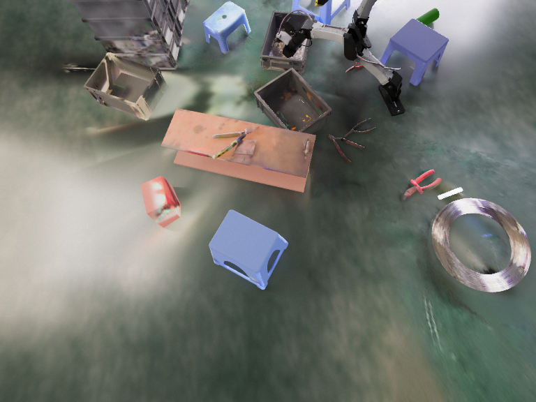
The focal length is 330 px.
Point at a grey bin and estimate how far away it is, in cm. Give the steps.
Pixel: (267, 99)
Endpoints: (270, 81), (316, 131)
Span in pixels = √((316 − 270)² + (131 − 81)²) = 68 px
True span ≈ 34.9 cm
Depth = focal length × true span / span in pixels = 330 × 34.9 / 68 = 169.4 cm
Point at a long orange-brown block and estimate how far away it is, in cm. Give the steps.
Pixel: (276, 156)
Endpoints: (166, 132), (309, 163)
Span in pixels = √((309 − 166)² + (163 − 132)²) = 146 px
True span ≈ 69.3 cm
Depth = focal length × true span / span in pixels = 330 × 69.3 / 146 = 156.6 cm
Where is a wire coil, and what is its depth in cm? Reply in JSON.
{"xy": [518, 262], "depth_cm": 139.3}
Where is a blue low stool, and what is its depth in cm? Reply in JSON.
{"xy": [232, 19], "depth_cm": 185.8}
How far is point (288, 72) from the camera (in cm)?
172.5
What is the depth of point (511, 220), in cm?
145.8
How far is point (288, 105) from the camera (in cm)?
179.1
